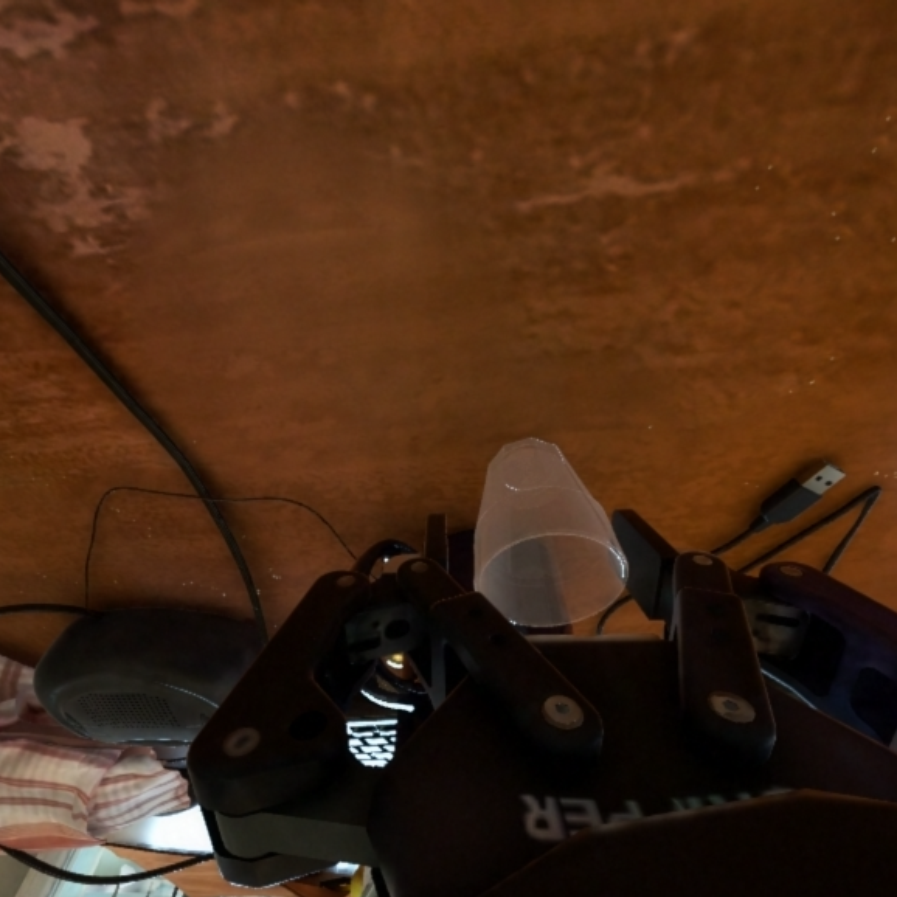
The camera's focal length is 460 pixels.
- would 5 cm of forward travel leave the gripper short of the usb cable at (x=772, y=509)
- no
- Based on the wrist camera, what up or down move of the end effector aligns it with the long black cable at (x=24, y=286)?
- It's 8.3 cm up.
- What's the approach-axis offset to the spot at (x=359, y=277) from the fingertips?
- Around 1.3 cm to go.
- Determine the left-right offset of the long black cable at (x=24, y=286) from the fingertips.
- Probably 16.6 cm left.
